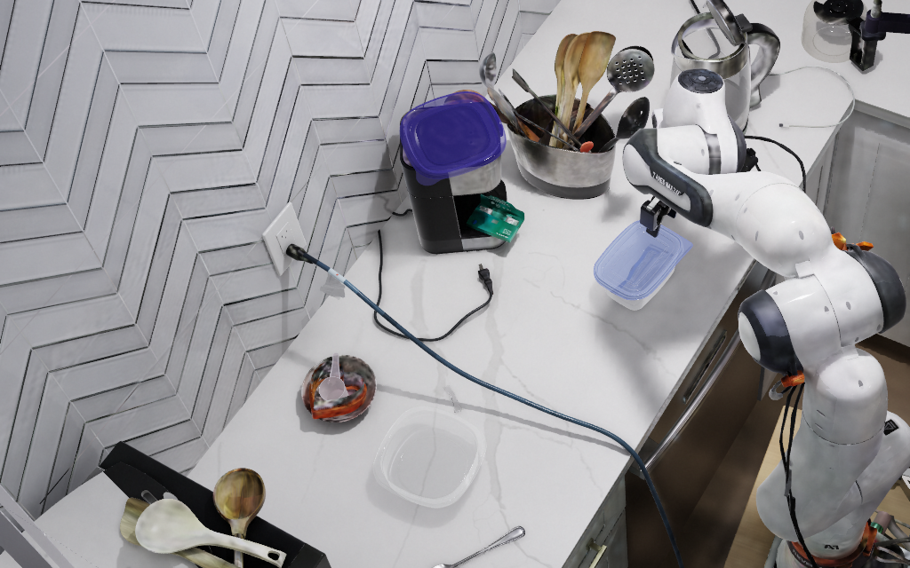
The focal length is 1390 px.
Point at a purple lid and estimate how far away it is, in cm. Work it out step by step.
Location: (435, 149)
Endpoints: (406, 153), (498, 116)
Size in the image = √((498 − 406)² + (153 − 116)²) = 99 px
Actual size ≈ 17.1 cm
Distance = focal length × actual size ÷ size in the image = 1390 × 17.1 ÷ 99 = 240.1 cm
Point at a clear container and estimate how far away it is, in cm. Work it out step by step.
Location: (437, 446)
Endpoints: (385, 434), (473, 478)
Size in the image = √((473 − 385)² + (478 − 434)²) = 98 px
Actual size ≈ 17.0 cm
Distance = focal length × actual size ÷ size in the image = 1390 × 17.0 ÷ 98 = 241.1 cm
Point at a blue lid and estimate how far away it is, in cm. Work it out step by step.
Location: (612, 263)
Endpoints: (615, 238), (664, 279)
Size in the image = √((664 − 615)² + (279 − 238)²) = 64 px
Actual size ≈ 11.7 cm
Distance = focal length × actual size ÷ size in the image = 1390 × 11.7 ÷ 64 = 254.1 cm
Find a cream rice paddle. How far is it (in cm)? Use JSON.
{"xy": [179, 528], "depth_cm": 191.9}
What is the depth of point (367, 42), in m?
2.30
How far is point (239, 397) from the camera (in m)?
2.42
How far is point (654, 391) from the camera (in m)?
2.36
